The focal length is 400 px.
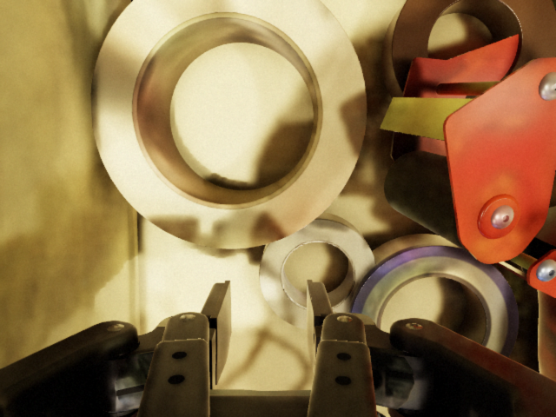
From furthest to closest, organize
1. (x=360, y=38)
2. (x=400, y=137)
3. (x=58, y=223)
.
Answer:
(x=360, y=38)
(x=400, y=137)
(x=58, y=223)

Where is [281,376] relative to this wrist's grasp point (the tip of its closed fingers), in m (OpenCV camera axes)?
(0.005, 0.060, 0.077)

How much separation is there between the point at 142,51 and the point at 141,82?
0.012 meters

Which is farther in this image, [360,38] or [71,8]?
[360,38]

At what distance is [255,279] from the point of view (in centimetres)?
22.6

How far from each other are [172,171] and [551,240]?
17.2 centimetres

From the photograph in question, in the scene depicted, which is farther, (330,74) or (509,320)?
(509,320)

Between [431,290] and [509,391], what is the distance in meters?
0.149

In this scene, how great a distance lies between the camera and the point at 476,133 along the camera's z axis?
12.3cm

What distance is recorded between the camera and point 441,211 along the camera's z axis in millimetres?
140

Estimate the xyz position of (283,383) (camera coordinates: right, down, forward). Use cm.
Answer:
(0.3, 10.4, 23.7)

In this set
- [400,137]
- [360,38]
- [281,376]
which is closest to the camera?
[400,137]

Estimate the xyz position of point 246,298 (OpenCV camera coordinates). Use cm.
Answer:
(-1.8, 5.2, 22.8)

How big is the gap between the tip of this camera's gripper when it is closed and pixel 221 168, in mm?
87

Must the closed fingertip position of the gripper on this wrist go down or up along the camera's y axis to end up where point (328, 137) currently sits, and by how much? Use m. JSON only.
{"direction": "up", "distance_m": 0.069}

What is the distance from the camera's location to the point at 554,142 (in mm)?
130

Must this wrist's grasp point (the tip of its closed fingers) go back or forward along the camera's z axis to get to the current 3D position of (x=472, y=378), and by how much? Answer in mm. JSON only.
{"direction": "back", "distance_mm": 73}

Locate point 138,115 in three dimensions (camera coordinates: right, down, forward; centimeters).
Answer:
(-5.9, -3.9, 17.0)

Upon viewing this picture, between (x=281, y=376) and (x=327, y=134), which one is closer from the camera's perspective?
(x=327, y=134)

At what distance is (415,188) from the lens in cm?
15.7

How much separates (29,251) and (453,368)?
13.3 centimetres

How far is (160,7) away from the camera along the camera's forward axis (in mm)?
160

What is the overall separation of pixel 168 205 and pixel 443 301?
15.8 centimetres

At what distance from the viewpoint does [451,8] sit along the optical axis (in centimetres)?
18.3

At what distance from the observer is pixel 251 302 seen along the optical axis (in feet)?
0.750

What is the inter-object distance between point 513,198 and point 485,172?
1.5 cm

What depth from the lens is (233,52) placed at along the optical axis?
204 millimetres
